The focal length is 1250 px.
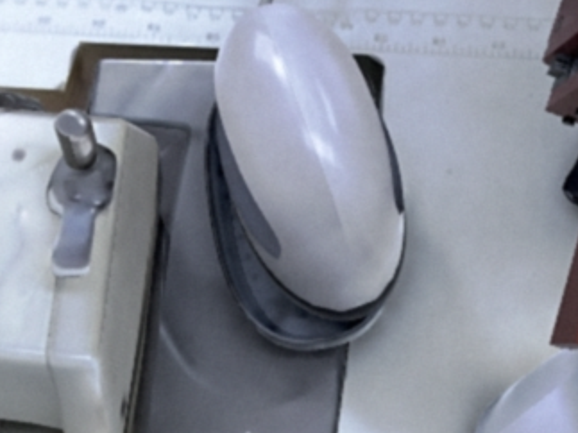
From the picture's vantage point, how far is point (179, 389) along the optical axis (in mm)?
501

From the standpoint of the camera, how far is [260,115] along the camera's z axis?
413mm

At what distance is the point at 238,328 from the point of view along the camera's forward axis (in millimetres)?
509

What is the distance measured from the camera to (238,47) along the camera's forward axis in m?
0.426

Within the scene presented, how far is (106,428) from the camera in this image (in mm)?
417

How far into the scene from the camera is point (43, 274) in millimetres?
405

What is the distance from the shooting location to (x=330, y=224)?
410 mm

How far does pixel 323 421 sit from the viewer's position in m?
0.492
